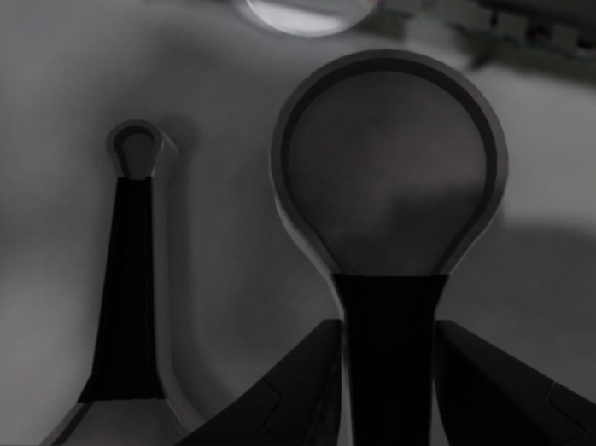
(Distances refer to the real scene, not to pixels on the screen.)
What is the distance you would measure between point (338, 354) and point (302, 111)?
0.189ft

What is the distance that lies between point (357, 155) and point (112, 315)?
9.1cm

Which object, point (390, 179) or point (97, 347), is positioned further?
point (97, 347)

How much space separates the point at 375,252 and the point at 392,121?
32 millimetres

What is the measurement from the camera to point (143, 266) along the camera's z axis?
0.500 ft

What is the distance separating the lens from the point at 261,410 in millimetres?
64

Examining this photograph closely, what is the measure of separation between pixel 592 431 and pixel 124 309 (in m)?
0.130

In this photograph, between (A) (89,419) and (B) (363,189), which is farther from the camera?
(A) (89,419)

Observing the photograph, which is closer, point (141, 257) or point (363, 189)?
point (363, 189)

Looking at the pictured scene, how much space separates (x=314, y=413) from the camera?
0.208 ft

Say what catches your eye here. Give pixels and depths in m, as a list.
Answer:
- spoon-shaped metal rod [406,142]: 0.109 m

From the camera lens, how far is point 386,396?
9.8 cm

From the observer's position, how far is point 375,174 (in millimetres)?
108

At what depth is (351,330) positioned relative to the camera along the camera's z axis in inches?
3.87

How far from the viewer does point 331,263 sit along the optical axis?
0.101 metres

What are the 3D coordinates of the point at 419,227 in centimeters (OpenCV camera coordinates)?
(2.8, 0.1, 10.4)

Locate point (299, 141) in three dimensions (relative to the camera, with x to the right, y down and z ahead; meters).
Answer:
(0.001, -0.019, 0.111)

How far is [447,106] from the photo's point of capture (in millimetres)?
111
